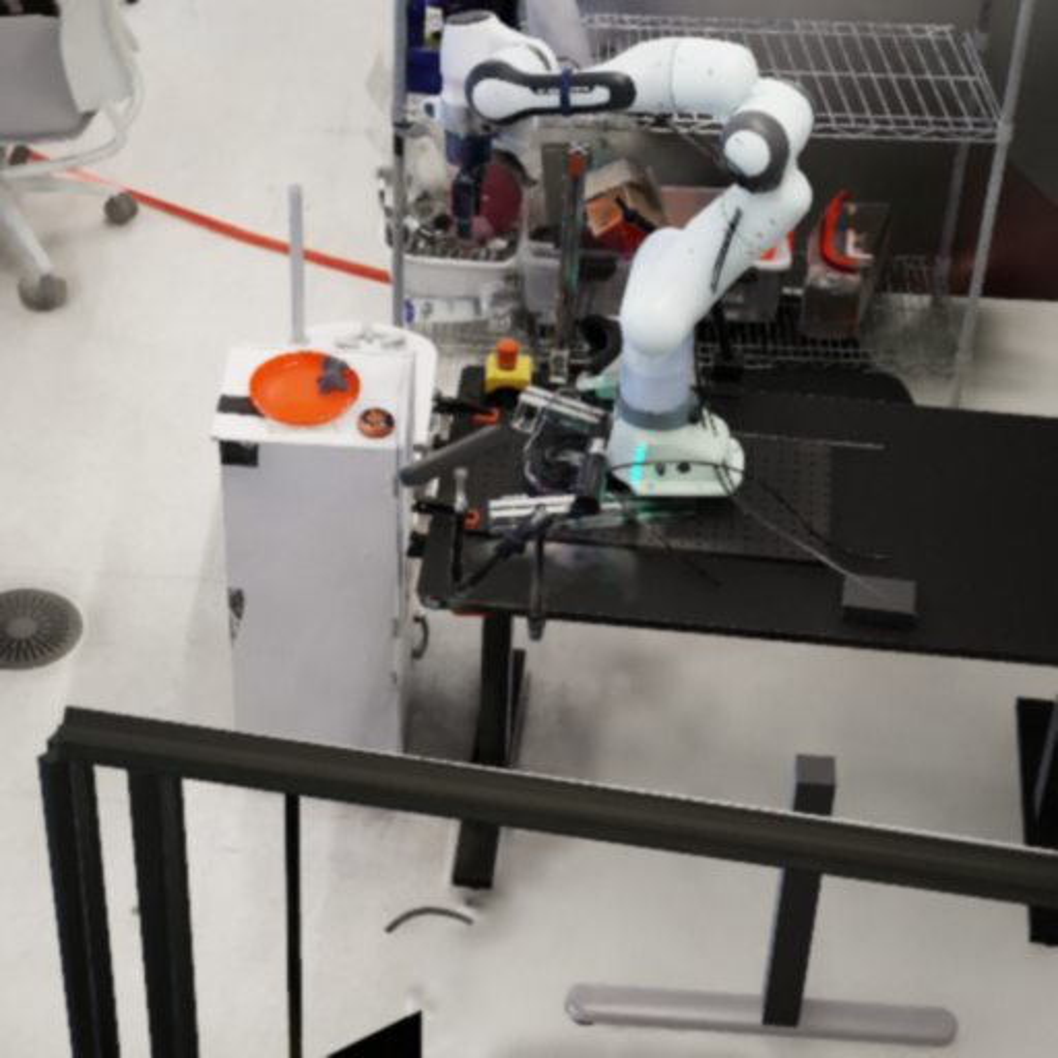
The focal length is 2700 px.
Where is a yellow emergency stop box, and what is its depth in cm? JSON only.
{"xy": [499, 383], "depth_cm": 455.3}
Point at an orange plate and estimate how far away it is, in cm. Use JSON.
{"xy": [282, 393], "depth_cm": 441.1}
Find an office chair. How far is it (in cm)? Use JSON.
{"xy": [83, 73], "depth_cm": 567.2}
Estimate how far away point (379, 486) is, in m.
4.370
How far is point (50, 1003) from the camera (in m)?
4.488
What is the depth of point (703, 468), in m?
4.310
